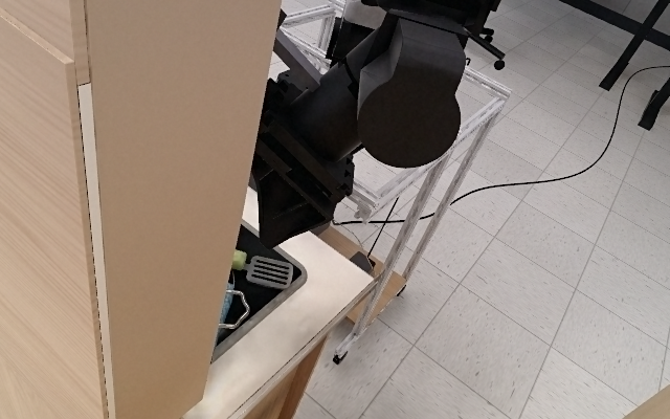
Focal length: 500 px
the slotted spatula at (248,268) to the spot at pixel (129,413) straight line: 7.7 inches
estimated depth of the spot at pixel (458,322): 55.7 inches
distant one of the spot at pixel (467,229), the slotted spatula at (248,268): The spot at pixel (467,229)
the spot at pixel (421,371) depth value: 49.8 inches
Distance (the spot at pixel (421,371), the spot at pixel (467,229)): 24.7 inches
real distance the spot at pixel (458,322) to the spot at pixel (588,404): 15.3 inches
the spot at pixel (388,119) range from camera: 10.8 inches
